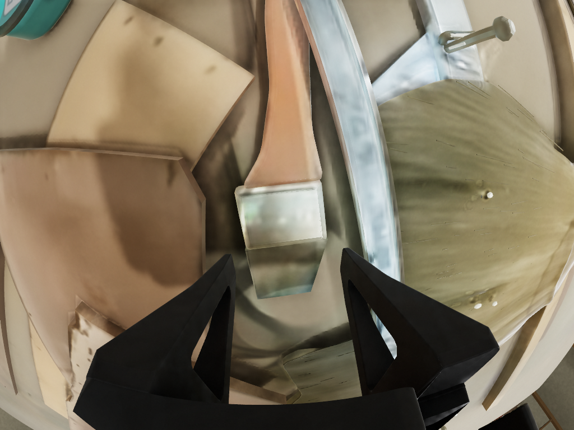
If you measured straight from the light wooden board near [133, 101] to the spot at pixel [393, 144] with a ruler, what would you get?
12.6 cm.
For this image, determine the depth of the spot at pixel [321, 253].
13.1 cm.
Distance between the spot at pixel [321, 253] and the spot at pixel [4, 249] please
23.3 cm.
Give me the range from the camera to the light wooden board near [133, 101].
9.7 cm.
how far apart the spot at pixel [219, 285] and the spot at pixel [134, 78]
10.1 cm.
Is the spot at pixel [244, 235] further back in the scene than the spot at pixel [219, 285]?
Yep.
